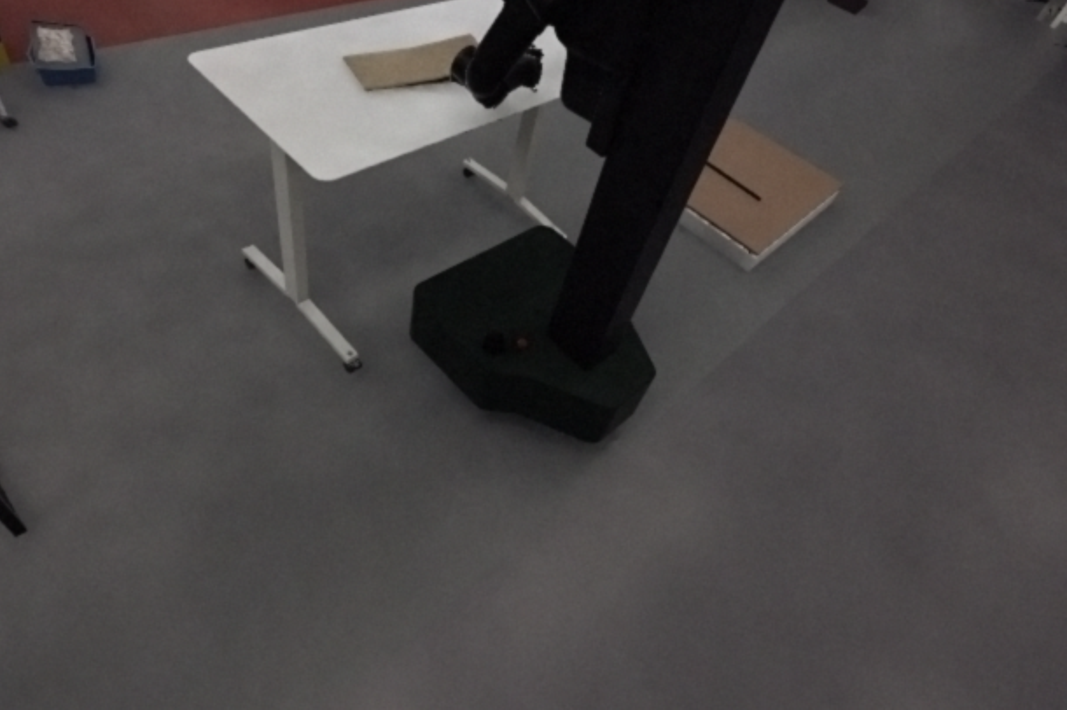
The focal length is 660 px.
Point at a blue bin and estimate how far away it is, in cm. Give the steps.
Position in the image: (63, 62)
Edge pixels: (26, 52), (96, 52)
Size in the image = 96 - 26 = 70 px
Actual size ≈ 28.4 cm
Depth = focal length × actual size / size in the image = 660 × 28.4 / 70 = 267.8 cm
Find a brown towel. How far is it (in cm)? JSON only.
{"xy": [431, 69], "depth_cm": 186.2}
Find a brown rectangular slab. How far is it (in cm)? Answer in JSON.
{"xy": [742, 147], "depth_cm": 340.9}
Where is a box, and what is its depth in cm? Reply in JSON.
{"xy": [716, 240], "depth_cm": 294.3}
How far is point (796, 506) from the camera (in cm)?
216.9
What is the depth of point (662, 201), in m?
1.472
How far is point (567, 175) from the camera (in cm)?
308.8
